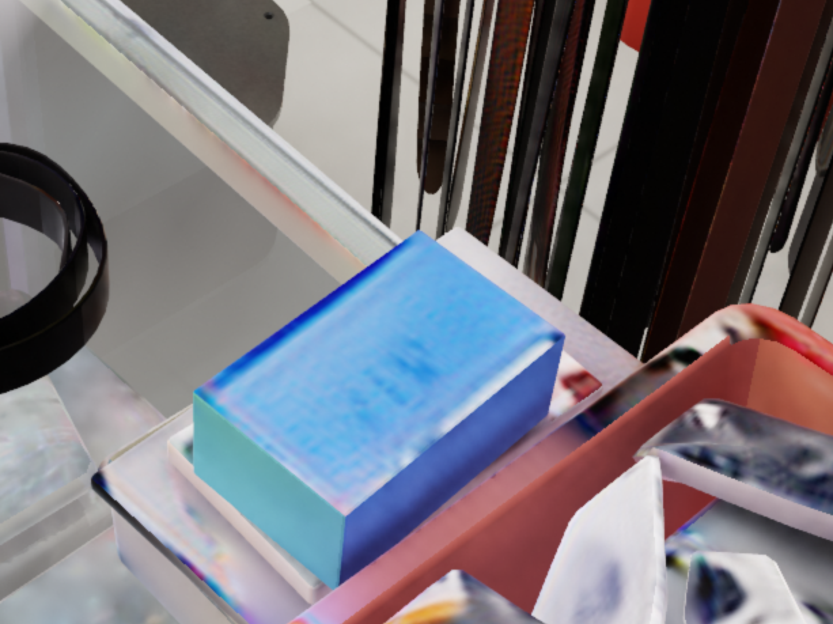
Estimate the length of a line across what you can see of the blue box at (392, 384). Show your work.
Actual span ~ 15.3 cm
Endpoints: (242, 513), (503, 289)
Span in the image = sqrt((503 - 242)**2 + (513 - 289)**2) = 344 px
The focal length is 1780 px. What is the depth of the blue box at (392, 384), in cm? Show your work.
Depth = focal length * actual span / span in the image = 1780 * 15.3 / 344 = 79.2 cm
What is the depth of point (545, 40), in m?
1.585
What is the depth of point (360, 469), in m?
0.729
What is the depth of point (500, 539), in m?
0.770
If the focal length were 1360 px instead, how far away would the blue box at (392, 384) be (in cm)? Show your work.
Depth = focal length * actual span / span in the image = 1360 * 15.3 / 344 = 60.5 cm
